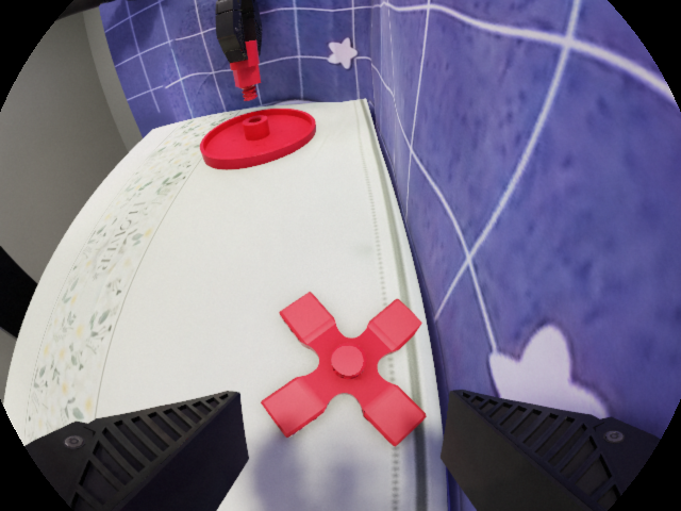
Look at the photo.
Question: Need the camera-distance difference: the red threaded column near 249,67 minus point 331,349. Use centimetres.
Answer: 10.2

Question: Guess how far the red round base plate near 282,125 is from the lens. Use centimetres.
Answer: 40.0

Question: Please compute the straight-line distance between the red threaded column near 249,67 and the red round base plate near 282,125. Use centimetres.
Answer: 13.5

